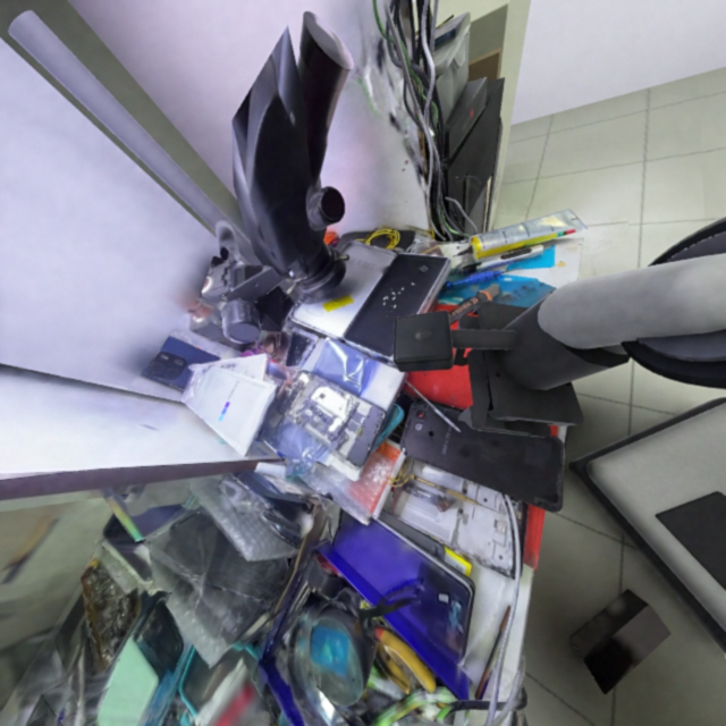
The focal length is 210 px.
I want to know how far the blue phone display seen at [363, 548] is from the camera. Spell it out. Two hundred fifty-eight millimetres
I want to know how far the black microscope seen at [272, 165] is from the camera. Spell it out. One hundred sixty-six millimetres
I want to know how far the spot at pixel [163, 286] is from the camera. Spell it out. Three hundred seventy-three millimetres
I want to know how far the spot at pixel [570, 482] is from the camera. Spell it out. Seven hundred fifty-seven millimetres
